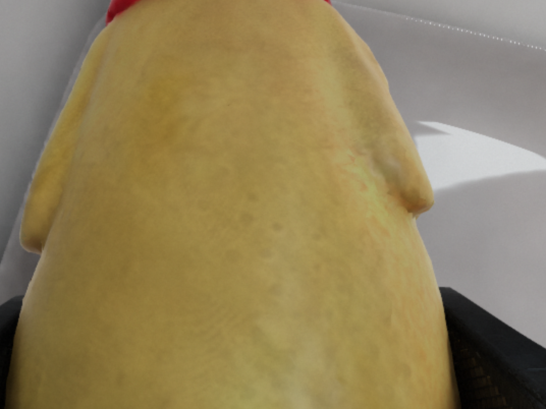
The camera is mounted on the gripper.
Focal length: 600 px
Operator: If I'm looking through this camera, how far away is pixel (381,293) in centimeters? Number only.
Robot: 8.9
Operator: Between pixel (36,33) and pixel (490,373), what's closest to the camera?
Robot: pixel (490,373)
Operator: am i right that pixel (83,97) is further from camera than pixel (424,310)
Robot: Yes.
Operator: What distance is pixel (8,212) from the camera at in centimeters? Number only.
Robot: 18.9
